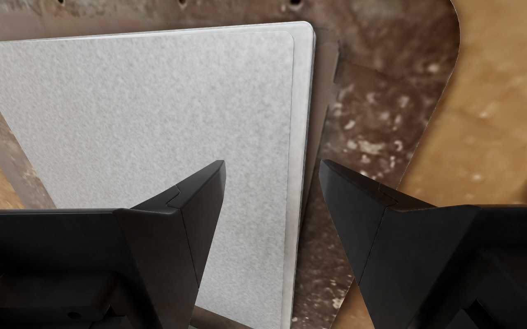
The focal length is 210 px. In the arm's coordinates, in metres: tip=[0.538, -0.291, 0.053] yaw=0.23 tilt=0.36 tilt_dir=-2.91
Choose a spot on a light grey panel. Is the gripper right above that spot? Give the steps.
Light grey panel: at (268, 24)
Going straight down, the gripper lands at: (286, 148)
Error right in the picture ≈ -0.015 m
Error up in the picture ≈ 0.067 m
Picture right, in the arm's axes = (cos(yaw), sin(yaw)) = (cos(0.23), sin(0.23)) = (0.974, 0.228)
Picture up, in the arm's axes = (-sin(yaw), cos(yaw)) = (-0.228, 0.974)
Move = error right × picture right + error up × picture up = -0.015 × (0.974, 0.228) + 0.067 × (-0.228, 0.974) = (-0.030, 0.062) m
Goal = tip + move = (0.538, -0.291) + (-0.030, 0.062) = (0.508, -0.229) m
Length of the move = √((-0.030)² + 0.062²) = 0.069 m
Lined up (within 0.02 m)? 0.069 ≥ 0.02, so no
